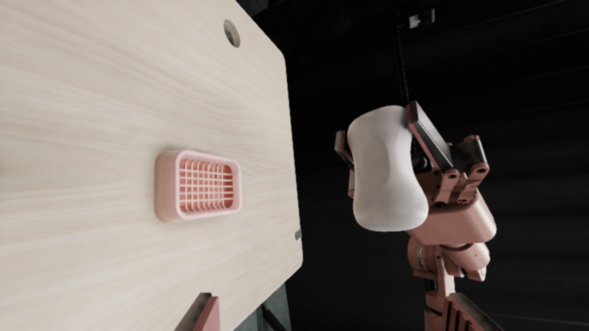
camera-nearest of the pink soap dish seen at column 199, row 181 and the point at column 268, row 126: the pink soap dish seen at column 199, row 181
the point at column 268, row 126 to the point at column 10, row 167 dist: 409 mm
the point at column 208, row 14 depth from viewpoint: 391 mm
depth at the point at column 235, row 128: 419 mm
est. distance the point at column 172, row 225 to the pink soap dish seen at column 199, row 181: 69 mm
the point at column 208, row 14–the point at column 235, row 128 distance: 194 mm
